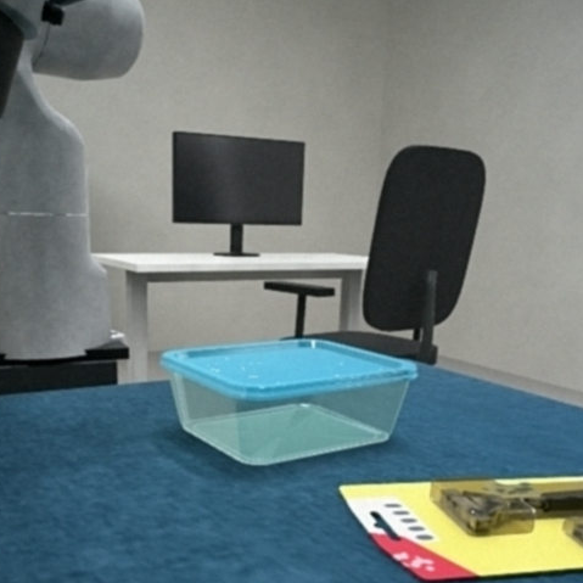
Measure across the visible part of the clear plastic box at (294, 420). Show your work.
Real size ≈ 14.4 cm
Edges: (178, 416), (394, 425)
Size in pixels = √((394 - 178)² + (425 - 416)²) = 216 px
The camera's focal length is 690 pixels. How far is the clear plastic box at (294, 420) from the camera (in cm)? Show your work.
Depth = focal length · real size / size in pixels = 690 · 14.4 / 216 = 46.0 cm
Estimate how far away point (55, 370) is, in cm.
68.7
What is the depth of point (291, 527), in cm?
33.2
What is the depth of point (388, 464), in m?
0.423
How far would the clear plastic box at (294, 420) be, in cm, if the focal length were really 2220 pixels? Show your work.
Depth = focal length · real size / size in pixels = 2220 · 14.4 / 216 = 148.0 cm
